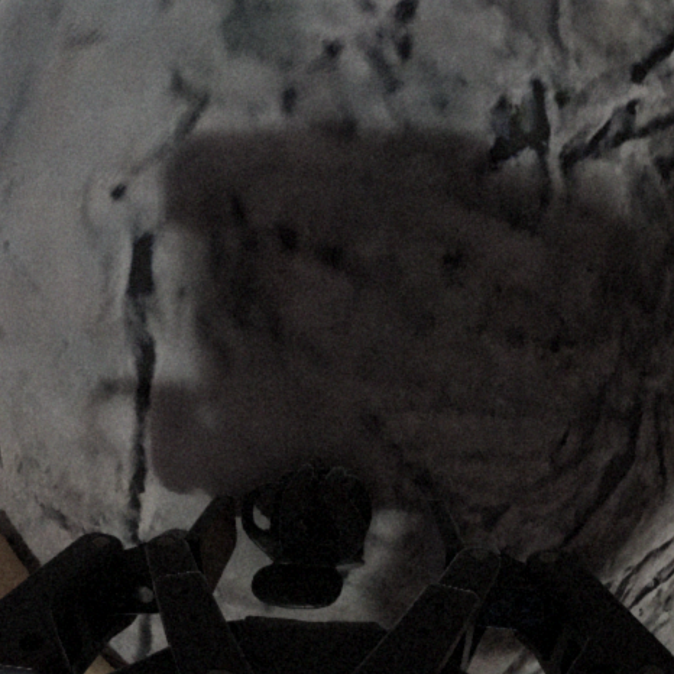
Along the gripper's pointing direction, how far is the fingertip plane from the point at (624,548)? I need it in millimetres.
I'd say 21 mm.
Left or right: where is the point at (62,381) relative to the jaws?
The answer is left.
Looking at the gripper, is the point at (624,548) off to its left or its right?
My answer: right.
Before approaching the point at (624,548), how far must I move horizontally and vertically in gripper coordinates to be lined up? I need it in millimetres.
It's 151 mm right and 46 mm down.
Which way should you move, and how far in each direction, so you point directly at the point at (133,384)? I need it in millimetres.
Translate 81 mm left and 48 mm up.
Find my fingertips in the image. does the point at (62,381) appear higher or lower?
In the image, the point at (62,381) appears higher than the fingertips.
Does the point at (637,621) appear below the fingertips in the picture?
Yes.
